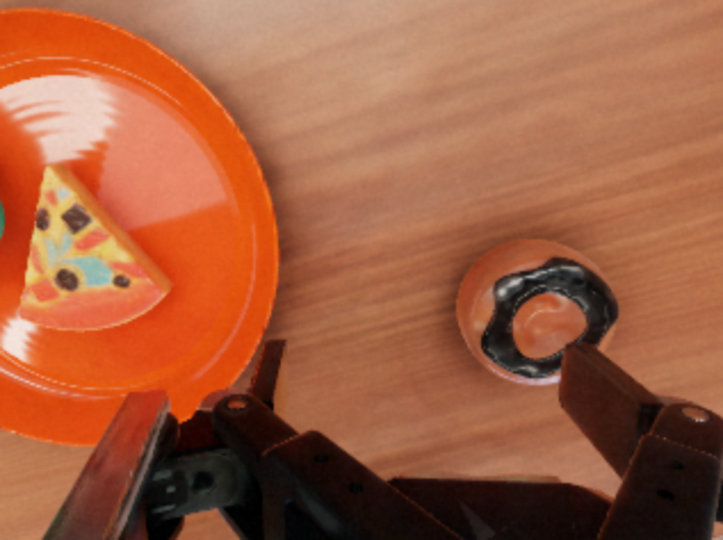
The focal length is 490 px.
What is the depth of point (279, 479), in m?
0.09
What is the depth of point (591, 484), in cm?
23.8
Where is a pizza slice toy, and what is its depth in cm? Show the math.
Position in the image: (99, 279)
Opposite edges: (18, 310), (115, 222)
Apparent size = sqrt((115 - 18)^2 + (310 - 222)^2) = 131 px
Actual size: about 5.7 cm
Distance from the camera = focal length * actual size / apparent size = 490 * 5.7 / 131 = 21.3 cm
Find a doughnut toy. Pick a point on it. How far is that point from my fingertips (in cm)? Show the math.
Where the fingertips would meet: pixel (415, 351), depth: about 16.5 cm
Doughnut toy: pixel (537, 299), depth: about 19.0 cm
Ahead = object depth - fingertip depth = 19.0 - 16.5 = 2.5 cm
Right of the fingertips: about 5.3 cm
Down from the fingertips: about -1.5 cm
Total distance = sqrt(ahead^2 + right^2 + down^2) = sqrt(2.5^2 + 5.3^2 + (-1.5)^2) = 6.0 cm
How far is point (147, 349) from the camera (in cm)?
23.0
